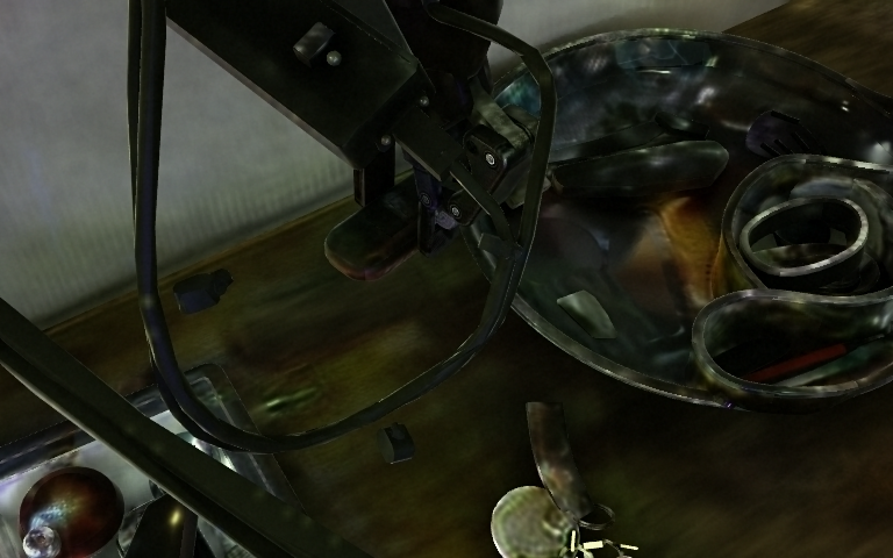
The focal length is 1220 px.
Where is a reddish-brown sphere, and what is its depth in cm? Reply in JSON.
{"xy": [64, 524], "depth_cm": 52.6}
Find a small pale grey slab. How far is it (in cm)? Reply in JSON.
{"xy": [591, 317], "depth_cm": 62.8}
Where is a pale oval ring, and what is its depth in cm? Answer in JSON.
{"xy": [785, 279], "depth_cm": 62.4}
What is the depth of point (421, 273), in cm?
67.1
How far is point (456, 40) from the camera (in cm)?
45.9
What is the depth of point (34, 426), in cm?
60.0
